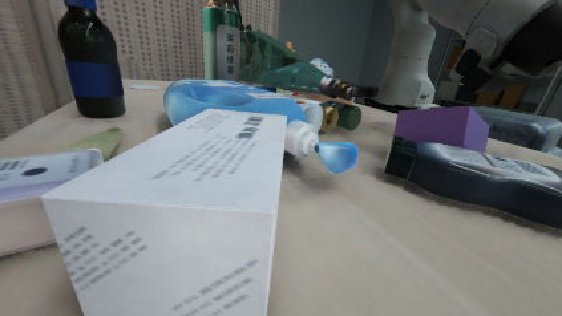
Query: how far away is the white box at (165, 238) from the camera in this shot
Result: 6.6 cm.
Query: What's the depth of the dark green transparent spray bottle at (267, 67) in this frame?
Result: Roughly 37.7 cm.
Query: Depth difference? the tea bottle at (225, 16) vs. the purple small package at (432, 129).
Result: Just about 13.3 cm.
